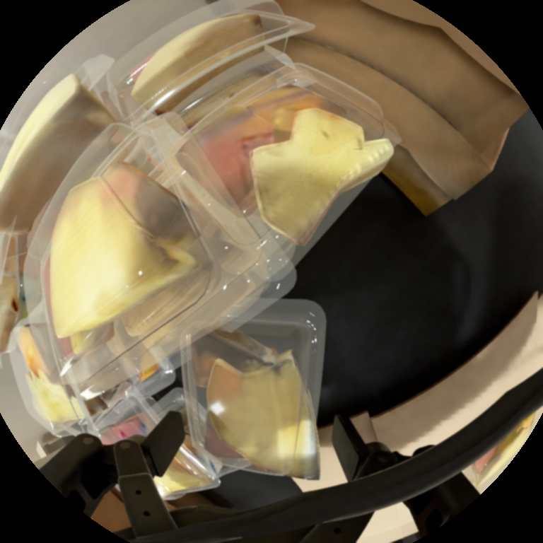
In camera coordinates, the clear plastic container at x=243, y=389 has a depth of 3.9 inches.
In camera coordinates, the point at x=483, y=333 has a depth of 4.6 inches.
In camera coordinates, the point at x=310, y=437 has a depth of 3.9 inches.
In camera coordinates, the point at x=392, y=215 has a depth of 5.6 inches.
